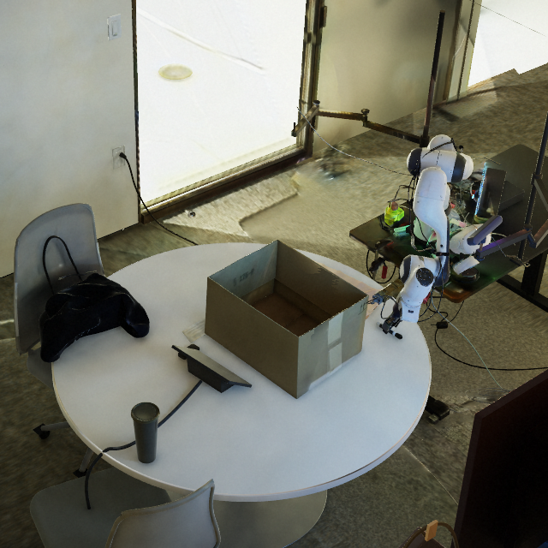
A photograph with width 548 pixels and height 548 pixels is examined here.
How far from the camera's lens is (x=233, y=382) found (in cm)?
399.1

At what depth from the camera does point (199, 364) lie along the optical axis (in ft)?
13.263

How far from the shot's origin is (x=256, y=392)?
4081 millimetres

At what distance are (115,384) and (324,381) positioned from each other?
74.6 cm

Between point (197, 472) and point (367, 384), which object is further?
point (367, 384)

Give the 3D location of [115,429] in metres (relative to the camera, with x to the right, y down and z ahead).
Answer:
(-0.537, 0.525, 3.907)

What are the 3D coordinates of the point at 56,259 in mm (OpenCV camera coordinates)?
(-863, -56, 4598)

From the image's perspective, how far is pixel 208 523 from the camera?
3.687 m

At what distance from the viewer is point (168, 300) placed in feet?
14.675

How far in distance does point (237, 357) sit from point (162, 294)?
46.4cm

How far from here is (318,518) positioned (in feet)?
14.962

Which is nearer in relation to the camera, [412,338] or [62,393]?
[62,393]

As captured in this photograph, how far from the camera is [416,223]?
4756mm

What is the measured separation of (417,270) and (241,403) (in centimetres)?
81.2

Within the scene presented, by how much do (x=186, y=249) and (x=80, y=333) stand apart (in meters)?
0.748

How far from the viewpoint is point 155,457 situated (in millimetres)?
3798

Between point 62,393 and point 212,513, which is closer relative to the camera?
point 212,513
